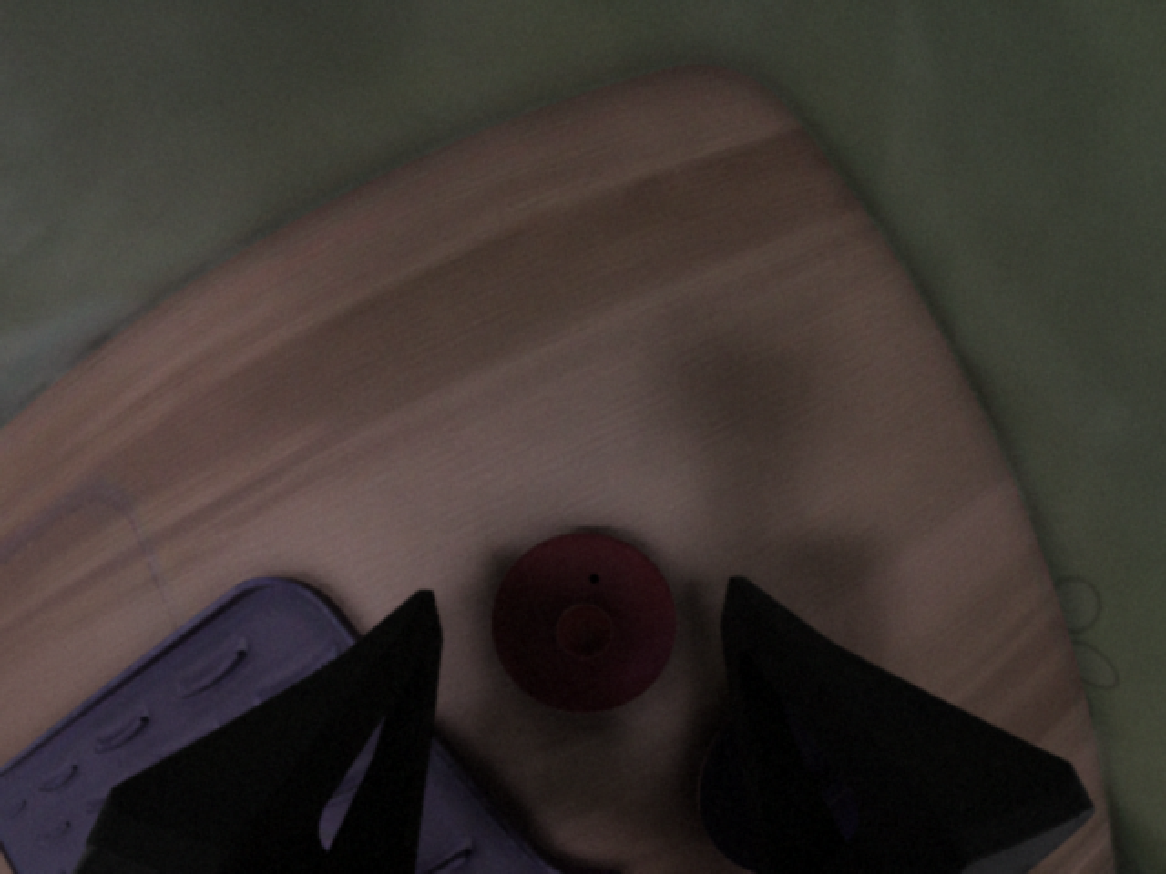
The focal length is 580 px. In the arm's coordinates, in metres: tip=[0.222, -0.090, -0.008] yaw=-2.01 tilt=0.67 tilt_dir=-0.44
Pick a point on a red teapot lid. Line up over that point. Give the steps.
Red teapot lid: pixel (580, 590)
Where the gripper would land: (579, 601)
Offset right in the image ≈ 0.000 m
Offset up in the image ≈ 0.002 m
Image right, in the arm's axes = (cos(yaw), sin(yaw)) = (cos(-2.01), sin(-2.01)) = (-0.425, -0.905)
Image up, in the arm's axes = (-sin(yaw), cos(yaw)) = (0.905, -0.425)
Move = offset right × image right + offset up × image up = 0.000 × (-0.425, -0.905) + 0.002 × (0.905, -0.425) = (0.002, -0.001) m
Target = tip + move = (0.222, -0.090) + (0.002, -0.001) = (0.224, -0.091) m
Length of the move = √(0.002² + (-0.001)²) = 0.002 m
Lined up before the move (within 0.02 m)? 0.002 < 0.02, so yes
